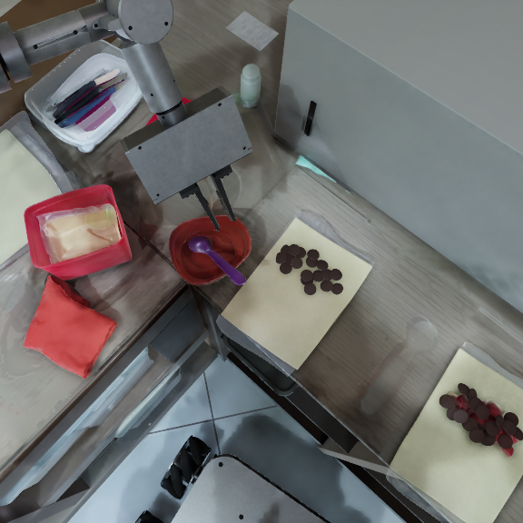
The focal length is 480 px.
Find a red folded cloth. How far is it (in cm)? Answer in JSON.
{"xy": [62, 325], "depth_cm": 81.9}
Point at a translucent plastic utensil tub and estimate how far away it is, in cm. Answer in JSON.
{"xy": [54, 82], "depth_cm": 98.8}
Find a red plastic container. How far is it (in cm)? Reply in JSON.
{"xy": [100, 193], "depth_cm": 83.4}
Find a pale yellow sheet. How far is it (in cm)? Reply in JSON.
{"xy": [271, 332], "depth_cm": 82.2}
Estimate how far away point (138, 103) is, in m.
0.993
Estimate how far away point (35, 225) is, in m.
0.835
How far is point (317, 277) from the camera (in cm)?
84.5
